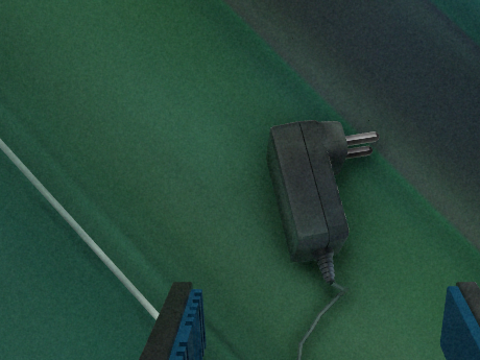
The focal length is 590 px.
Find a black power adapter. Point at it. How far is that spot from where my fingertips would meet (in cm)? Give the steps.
Where the fingertips would meet: pixel (323, 315), depth: about 18.2 cm
Black power adapter: pixel (289, 158), depth: about 27.2 cm
Forward = object depth - fingertip depth = 27.2 - 18.2 = 9.0 cm
Right of the fingertips: about -1.1 cm
Down from the fingertips: about -6.3 cm
Distance = sqrt(forward^2 + right^2 + down^2) = sqrt(9.0^2 + (-1.1)^2 + (-6.3)^2) = 11.0 cm
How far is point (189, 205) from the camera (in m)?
0.296
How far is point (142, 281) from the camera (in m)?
0.281
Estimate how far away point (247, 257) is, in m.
0.291
